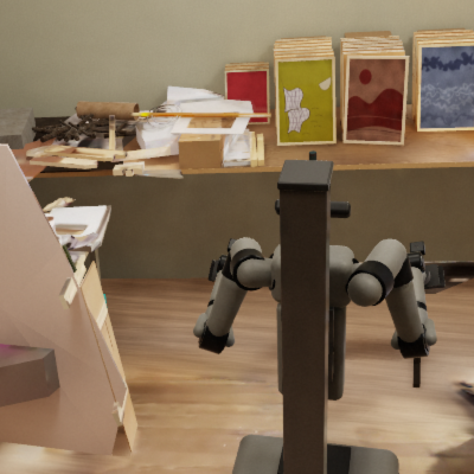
What size is the framed artwork @ <384, 97> along its longest edge?
0.31 meters
What is the distance between the camera and the blue framed artwork @ <443, 84>?
3.21 meters
how far the framed artwork @ <384, 97> from the cardboard tube @ <104, 109>
1.04 meters
the framed artwork @ <384, 97> how wide
0.21 meters
